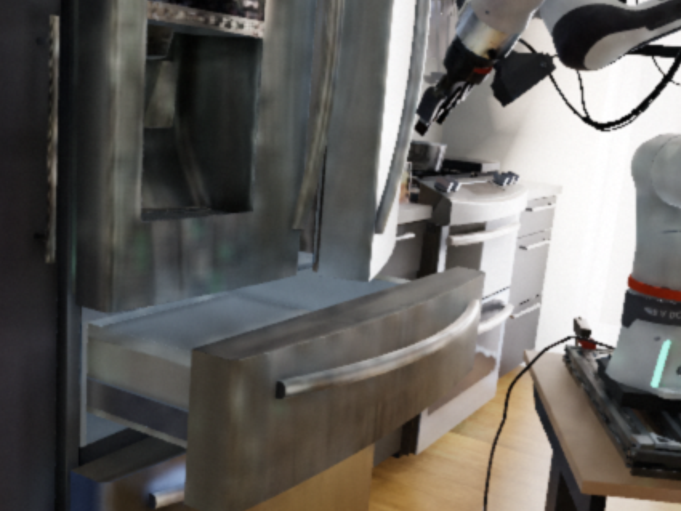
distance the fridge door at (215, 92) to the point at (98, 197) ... 0.33 meters
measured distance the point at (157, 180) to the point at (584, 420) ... 0.78 meters
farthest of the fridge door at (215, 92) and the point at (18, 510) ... the fridge door at (215, 92)
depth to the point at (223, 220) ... 1.32 meters
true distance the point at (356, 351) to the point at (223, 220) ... 0.30 meters
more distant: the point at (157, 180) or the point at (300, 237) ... the point at (300, 237)
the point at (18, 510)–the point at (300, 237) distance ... 0.68 meters
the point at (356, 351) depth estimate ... 1.29 meters
